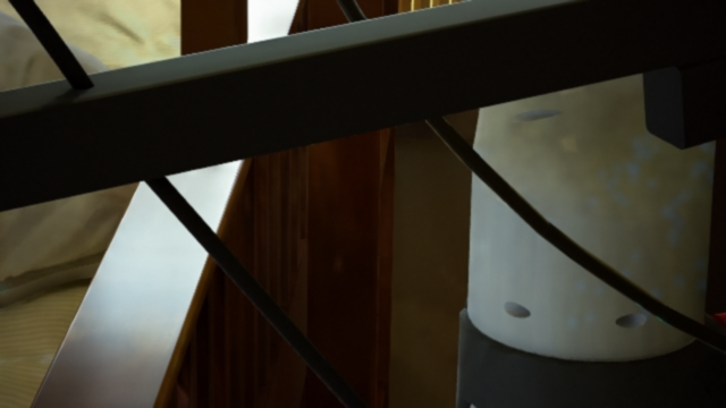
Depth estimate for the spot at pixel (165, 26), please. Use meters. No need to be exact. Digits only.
2.1
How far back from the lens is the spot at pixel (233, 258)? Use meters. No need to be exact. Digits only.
0.6
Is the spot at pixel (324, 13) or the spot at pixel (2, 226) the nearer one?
spot at pixel (2, 226)
